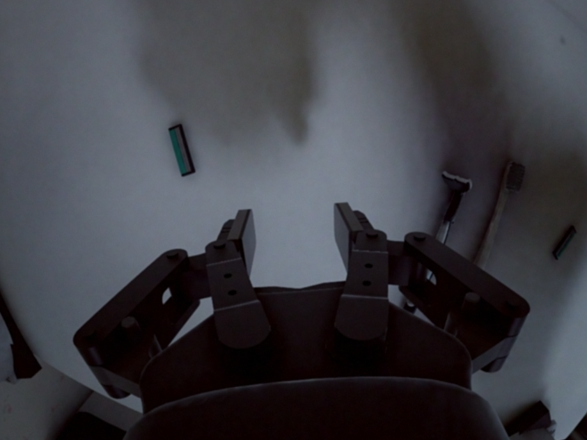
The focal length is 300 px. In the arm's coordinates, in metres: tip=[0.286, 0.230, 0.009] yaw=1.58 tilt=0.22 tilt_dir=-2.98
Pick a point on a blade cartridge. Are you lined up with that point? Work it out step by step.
Blade cartridge: at (176, 130)
Going straight down, the gripper lands at: (295, 207)
Offset right in the image ≈ -0.083 m
Offset up in the image ≈ 0.064 m
Image right, in the arm's axes = (cos(yaw), sin(yaw)) = (cos(1.58), sin(1.58)) = (-0.009, 1.000)
Image up, in the arm's axes = (-sin(yaw), cos(yaw)) = (-1.000, -0.009)
Move = offset right * image right + offset up * image up = -0.083 * (-0.009, 1.000) + 0.064 * (-1.000, -0.009) = (-0.063, -0.084) m
Target = tip + move = (0.286, 0.230) + (-0.063, -0.084) = (0.223, 0.146) m
Length of the move = sqrt((-0.063)^2 + (-0.084)^2) = 0.105 m
Lined up (within 0.02 m)? 0.105 >= 0.02, so no
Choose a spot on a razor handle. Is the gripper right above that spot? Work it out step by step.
Razor handle: at (450, 213)
Going straight down, the gripper lands at: (295, 207)
Offset right in the image ≈ 0.118 m
Offset up in the image ≈ -0.012 m
Image right, in the arm's axes = (cos(yaw), sin(yaw)) = (cos(1.58), sin(1.58)) = (-0.009, 1.000)
Image up, in the arm's axes = (-sin(yaw), cos(yaw)) = (-1.000, -0.009)
Move = offset right * image right + offset up * image up = 0.118 * (-0.009, 1.000) + (-0.012) * (-1.000, -0.009) = (0.011, 0.118) m
Target = tip + move = (0.286, 0.230) + (0.011, 0.118) = (0.297, 0.348) m
Length of the move = sqrt(0.011^2 + 0.118^2) = 0.119 m
Lined up (within 0.02 m)? 0.119 >= 0.02, so no
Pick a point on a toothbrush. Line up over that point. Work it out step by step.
Toothbrush: at (508, 182)
Going straight down, the gripper lands at: (295, 207)
Offset right in the image ≈ 0.176 m
Offset up in the image ≈ 0.010 m
Image right, in the arm's axes = (cos(yaw), sin(yaw)) = (cos(1.58), sin(1.58)) = (-0.009, 1.000)
Image up, in the arm's axes = (-sin(yaw), cos(yaw)) = (-1.000, -0.009)
Move = offset right * image right + offset up * image up = 0.176 * (-0.009, 1.000) + 0.010 * (-1.000, -0.009) = (-0.012, 0.176) m
Target = tip + move = (0.286, 0.230) + (-0.012, 0.176) = (0.274, 0.406) m
Length of the move = sqrt((-0.012)^2 + 0.176^2) = 0.176 m
Lined up before moving (within 0.02 m)? 0.176 >= 0.02, so no
